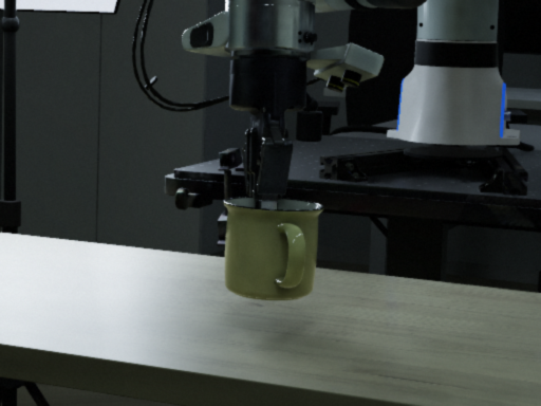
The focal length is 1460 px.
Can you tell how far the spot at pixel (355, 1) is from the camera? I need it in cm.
144
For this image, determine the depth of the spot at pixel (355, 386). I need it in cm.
119
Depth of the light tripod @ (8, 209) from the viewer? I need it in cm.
219
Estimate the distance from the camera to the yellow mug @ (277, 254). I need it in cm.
134
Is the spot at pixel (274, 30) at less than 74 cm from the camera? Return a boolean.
False
